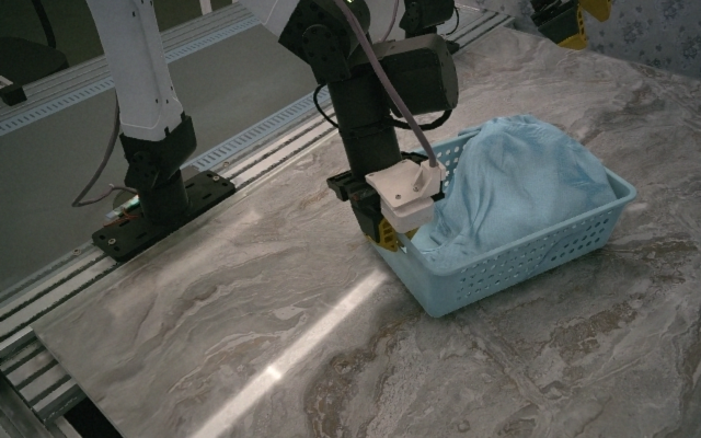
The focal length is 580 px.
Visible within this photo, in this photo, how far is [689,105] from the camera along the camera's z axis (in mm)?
1012

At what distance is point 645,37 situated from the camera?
1167 mm

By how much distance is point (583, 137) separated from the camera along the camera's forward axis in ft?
3.099

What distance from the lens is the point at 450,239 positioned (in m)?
0.742

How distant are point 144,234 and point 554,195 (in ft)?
1.750

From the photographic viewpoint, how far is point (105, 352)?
644mm

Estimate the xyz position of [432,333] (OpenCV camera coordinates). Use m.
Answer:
(0.091, 0.128, 0.652)

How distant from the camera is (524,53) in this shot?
1186 millimetres

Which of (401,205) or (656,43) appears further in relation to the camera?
(656,43)

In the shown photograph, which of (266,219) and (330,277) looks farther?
(266,219)

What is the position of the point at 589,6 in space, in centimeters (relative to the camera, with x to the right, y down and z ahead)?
(37.0, -33.0, 90.1)

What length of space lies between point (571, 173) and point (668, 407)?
0.286 m

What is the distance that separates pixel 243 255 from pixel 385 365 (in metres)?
0.246

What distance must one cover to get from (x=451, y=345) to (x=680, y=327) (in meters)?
0.258

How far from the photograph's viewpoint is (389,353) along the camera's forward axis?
633 mm

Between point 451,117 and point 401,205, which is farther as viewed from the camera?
point 451,117

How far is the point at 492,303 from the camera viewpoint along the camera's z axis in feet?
2.238
